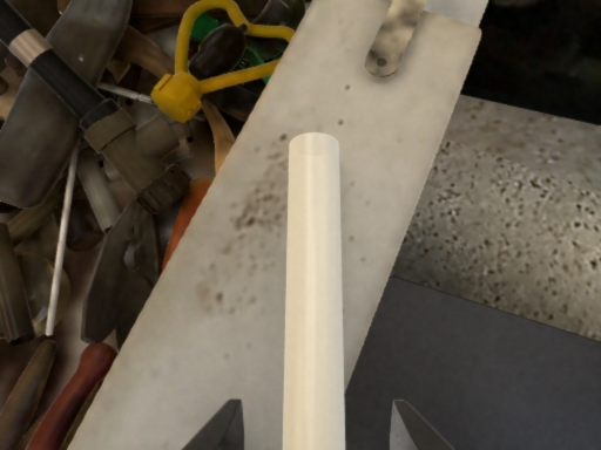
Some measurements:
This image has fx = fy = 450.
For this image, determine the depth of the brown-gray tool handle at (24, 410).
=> That's 25.7 cm.
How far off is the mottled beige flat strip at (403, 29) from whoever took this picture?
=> The camera is 17.2 cm from the mottled beige flat strip at (403, 29).
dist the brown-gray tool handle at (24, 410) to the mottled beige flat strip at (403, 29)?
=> roughly 27.9 cm
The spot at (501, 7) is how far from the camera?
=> Approximately 59.0 cm.
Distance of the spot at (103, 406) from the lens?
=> Somewhere near 13.4 cm.
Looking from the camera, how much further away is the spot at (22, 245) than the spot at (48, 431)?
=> Roughly 8.0 cm farther from the camera.
